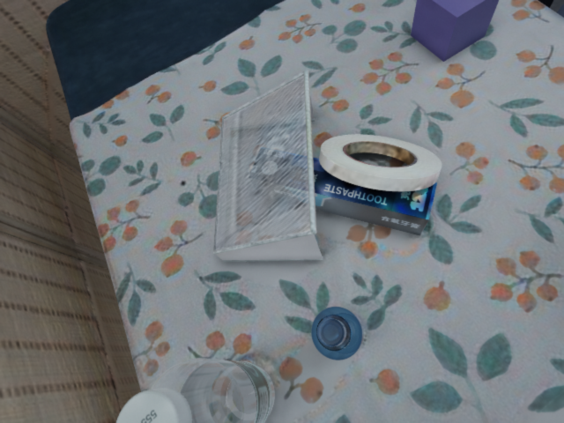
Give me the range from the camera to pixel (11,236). 60.4cm
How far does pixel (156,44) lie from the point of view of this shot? 61.5cm
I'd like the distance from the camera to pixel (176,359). 38.9cm
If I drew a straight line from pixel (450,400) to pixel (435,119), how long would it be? 32.8cm
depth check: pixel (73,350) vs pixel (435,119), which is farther pixel (73,350)
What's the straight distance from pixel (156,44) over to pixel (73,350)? 54.3cm
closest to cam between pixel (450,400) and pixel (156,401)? pixel (156,401)
